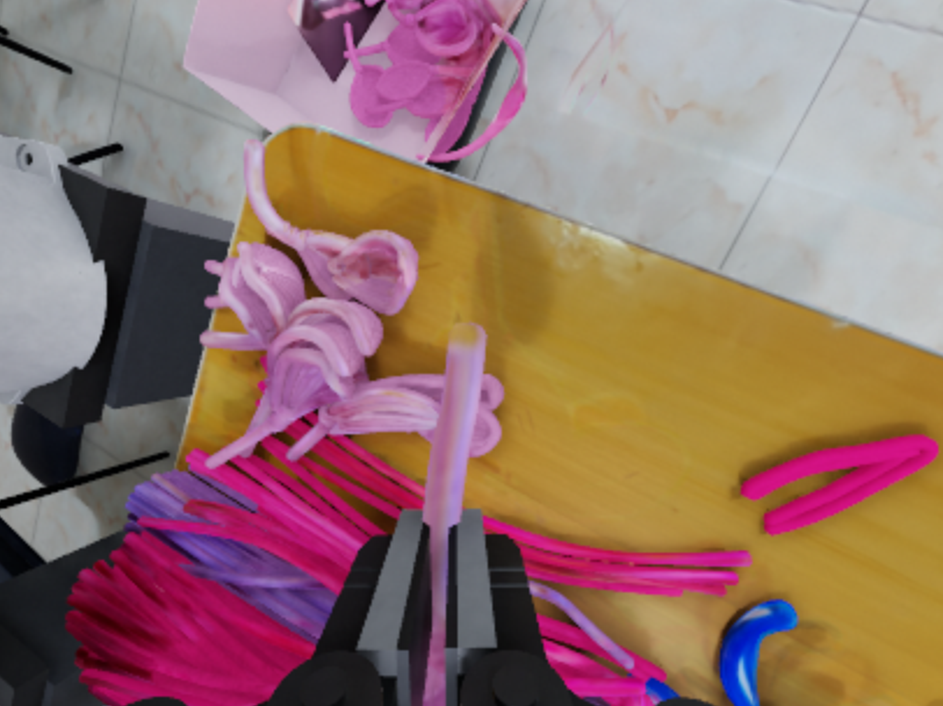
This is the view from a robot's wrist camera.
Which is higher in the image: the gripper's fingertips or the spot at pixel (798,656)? the gripper's fingertips
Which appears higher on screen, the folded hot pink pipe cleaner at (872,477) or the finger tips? the folded hot pink pipe cleaner at (872,477)
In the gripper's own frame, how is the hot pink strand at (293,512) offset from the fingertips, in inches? left 3.4in, down 2.5in, forward 5.1in
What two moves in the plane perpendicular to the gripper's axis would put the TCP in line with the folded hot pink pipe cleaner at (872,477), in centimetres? right 17.5cm, down 2.2cm
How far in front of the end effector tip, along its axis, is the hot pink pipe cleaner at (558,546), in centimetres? 11.9cm
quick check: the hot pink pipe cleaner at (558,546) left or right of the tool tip right
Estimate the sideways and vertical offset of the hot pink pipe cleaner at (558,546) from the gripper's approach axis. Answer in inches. right 2.1in, down 3.0in
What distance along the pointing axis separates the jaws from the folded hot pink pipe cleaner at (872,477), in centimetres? 8.8cm
